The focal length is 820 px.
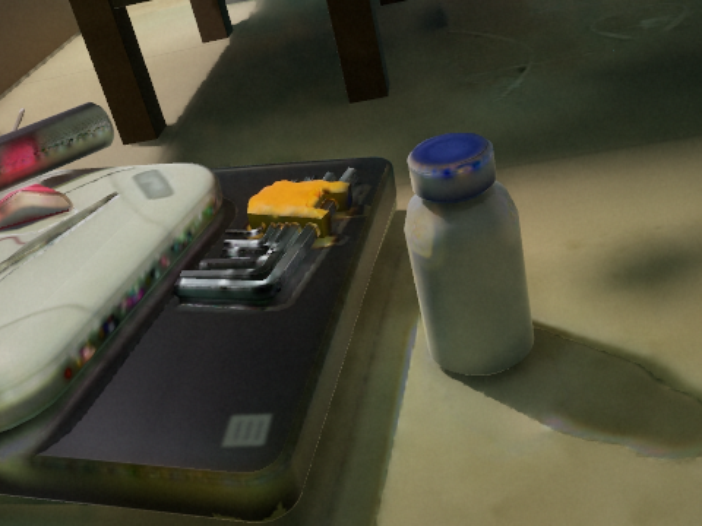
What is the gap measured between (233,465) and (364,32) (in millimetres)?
431

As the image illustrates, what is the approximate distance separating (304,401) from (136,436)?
0.060 meters

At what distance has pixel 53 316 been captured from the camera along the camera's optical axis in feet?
1.039

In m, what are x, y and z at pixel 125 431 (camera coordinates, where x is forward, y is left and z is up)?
(0.287, 0.080, -0.060)

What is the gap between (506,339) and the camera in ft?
1.068

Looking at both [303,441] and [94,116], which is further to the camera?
[94,116]

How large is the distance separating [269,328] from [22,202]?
15.1 cm

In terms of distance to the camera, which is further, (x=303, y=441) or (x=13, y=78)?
(x=13, y=78)

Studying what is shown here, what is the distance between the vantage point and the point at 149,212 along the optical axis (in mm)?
388

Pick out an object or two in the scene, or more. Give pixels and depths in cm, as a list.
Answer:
- small white bottle (448, 279): 31.1 cm
- small pink wedge (5, 216): 39.1 cm
- long dark tube (72, 127): 43.5 cm

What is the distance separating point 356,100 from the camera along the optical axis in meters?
0.649

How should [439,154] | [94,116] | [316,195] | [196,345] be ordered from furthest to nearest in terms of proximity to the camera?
[94,116] → [316,195] → [196,345] → [439,154]

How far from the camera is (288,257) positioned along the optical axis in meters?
0.359

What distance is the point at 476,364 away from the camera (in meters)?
0.330

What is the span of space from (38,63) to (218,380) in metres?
0.851

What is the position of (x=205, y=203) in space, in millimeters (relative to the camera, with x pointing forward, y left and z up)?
(407, 73, 30)

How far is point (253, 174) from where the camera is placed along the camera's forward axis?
18.34 inches

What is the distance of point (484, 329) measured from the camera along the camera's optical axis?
0.321 meters
